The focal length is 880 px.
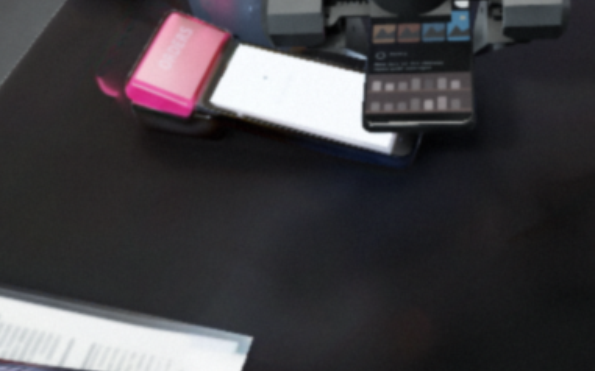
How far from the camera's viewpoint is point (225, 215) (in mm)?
649

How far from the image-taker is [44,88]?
77.0 cm

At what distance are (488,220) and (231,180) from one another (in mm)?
194

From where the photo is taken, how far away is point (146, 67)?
0.676 metres

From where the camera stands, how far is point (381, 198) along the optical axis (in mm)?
636

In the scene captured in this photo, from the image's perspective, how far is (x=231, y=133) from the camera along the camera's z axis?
700 mm

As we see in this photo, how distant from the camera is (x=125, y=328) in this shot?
1.967 feet

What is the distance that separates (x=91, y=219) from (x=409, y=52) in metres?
0.268

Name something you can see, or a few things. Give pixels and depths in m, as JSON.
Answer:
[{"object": "order terminal", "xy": [283, 91], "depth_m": 0.677}]

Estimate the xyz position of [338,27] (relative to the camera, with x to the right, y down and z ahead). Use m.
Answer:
(0.026, -0.100, 0.553)

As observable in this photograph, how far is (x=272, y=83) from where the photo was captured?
0.681 meters

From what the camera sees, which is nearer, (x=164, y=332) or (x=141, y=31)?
(x=164, y=332)

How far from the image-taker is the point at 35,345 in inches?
23.71

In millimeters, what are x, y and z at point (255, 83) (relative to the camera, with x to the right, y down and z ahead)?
(-33, -79, 682)

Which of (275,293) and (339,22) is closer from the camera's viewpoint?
(339,22)

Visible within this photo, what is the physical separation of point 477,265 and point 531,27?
0.541 feet

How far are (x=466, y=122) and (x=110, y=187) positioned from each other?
284mm

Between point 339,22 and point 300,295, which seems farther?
point 300,295
